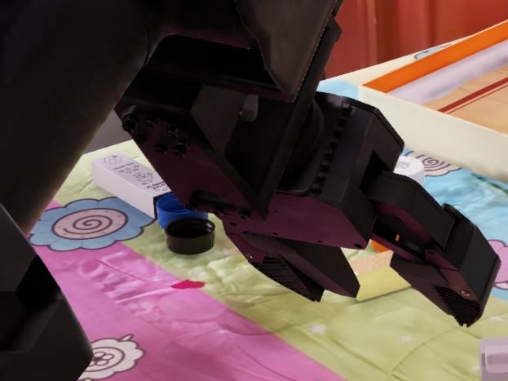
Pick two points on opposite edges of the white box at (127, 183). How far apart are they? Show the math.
Real span ≈ 2.7 cm
Edge pixels: (119, 198), (140, 163)
Span in pixels = √((140 − 119)² + (198 − 163)²) = 41 px
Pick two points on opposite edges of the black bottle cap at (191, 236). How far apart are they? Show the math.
Real span ≈ 3.0 cm
Edge pixels: (165, 236), (215, 236)
Span in pixels = 215 − 165 = 50 px
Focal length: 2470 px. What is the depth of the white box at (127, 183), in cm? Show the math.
Distance = focal length × real span / span in pixels = 2470 × 2.7 / 41 = 162.7 cm
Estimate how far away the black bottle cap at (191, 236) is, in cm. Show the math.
Distance = focal length × real span / span in pixels = 2470 × 3.0 / 50 = 148.2 cm
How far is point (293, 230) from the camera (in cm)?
113.3
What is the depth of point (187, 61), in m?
0.986
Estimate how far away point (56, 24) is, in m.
0.878
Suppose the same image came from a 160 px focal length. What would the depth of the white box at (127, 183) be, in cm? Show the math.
Distance = focal length × real span / span in pixels = 160 × 2.7 / 41 = 10.5 cm
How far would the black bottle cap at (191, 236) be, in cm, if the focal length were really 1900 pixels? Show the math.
Distance = focal length × real span / span in pixels = 1900 × 3.0 / 50 = 114.0 cm
